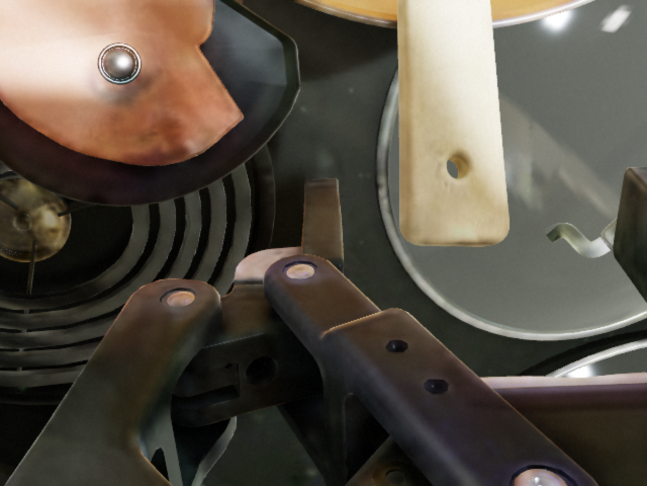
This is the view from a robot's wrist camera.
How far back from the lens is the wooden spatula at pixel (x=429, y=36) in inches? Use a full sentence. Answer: Measured from the camera, the wooden spatula at pixel (x=429, y=36) is 7.4 inches away.
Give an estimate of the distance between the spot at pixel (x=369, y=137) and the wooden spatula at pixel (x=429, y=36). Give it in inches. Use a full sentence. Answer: The segment joining the spot at pixel (x=369, y=137) and the wooden spatula at pixel (x=429, y=36) has a length of 7.4 inches.
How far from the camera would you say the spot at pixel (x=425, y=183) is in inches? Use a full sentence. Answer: The scene depth at the spot at pixel (x=425, y=183) is 7.2 inches.
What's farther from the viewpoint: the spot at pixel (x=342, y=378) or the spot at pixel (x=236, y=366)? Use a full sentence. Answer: Of the spot at pixel (x=342, y=378) and the spot at pixel (x=236, y=366), the camera is farther from the spot at pixel (x=236, y=366).
